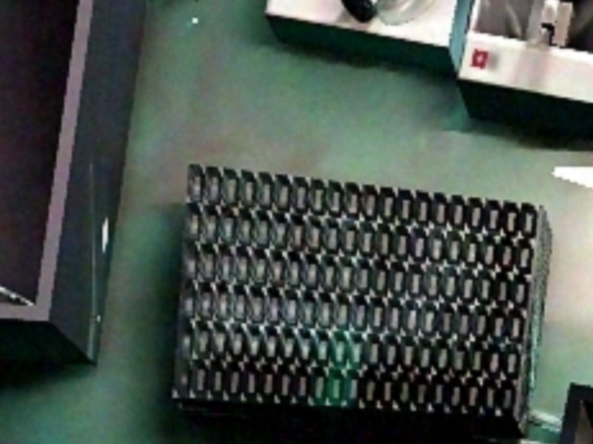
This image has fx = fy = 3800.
Question: Q: distance between the black perforated tray @ (409,273) and the box-shaped machine @ (540,80), in feet? Reply in plain English.
Answer: About 0.6ft, straight-line.

Question: What distance separates the black perforated tray @ (409,273) from the camera, in feet? Reply in plain English.
Answer: Somewhere near 10.5ft.

Question: How far apart are pixel (399,42) and pixel (417,401) in real space, point to point, in feet? Reply in plain English.
Answer: The distance is about 1.1ft.

Question: Estimate the real-world distance between pixel (91,32) and pixel (29,260). (in feet) Reply in plain English.
Answer: It comes to 1.0ft.

